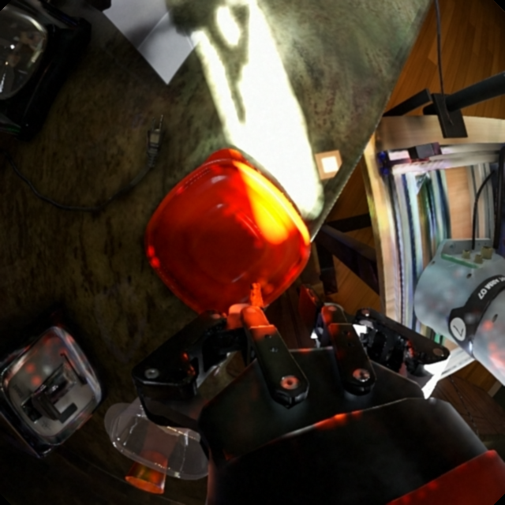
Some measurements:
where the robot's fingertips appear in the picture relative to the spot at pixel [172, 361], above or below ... above
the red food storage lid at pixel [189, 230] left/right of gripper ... left
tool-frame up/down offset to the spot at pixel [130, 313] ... 7 cm down
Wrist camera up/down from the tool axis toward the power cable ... up
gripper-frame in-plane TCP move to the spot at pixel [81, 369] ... 26 cm to the left and 15 cm down
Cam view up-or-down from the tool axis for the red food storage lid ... up
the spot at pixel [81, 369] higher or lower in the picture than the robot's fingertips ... lower
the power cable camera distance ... 21 cm
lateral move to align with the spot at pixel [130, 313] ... 17 cm to the left
